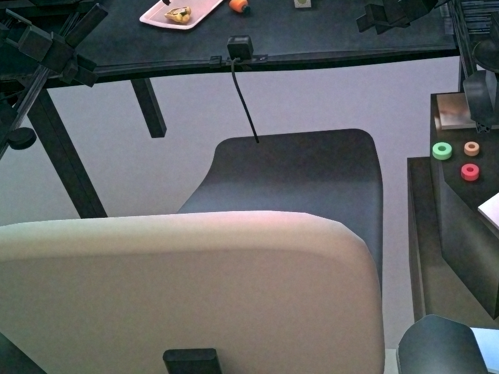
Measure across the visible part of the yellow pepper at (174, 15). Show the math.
Actual size ~ 5.8 cm
Edges: (166, 17), (190, 13)
Size in pixels = sqrt((190 - 166)**2 + (17 - 13)**2) = 24 px
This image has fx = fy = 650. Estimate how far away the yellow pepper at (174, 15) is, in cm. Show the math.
Depth = focal length * actual size / size in pixels = 650 * 5.8 / 24 = 157.1 cm
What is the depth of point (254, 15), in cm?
145.0
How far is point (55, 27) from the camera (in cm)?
151.7
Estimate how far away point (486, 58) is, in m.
1.047
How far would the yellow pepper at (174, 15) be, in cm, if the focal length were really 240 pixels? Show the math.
Depth = focal length * actual size / size in pixels = 240 * 5.8 / 24 = 58.0 cm
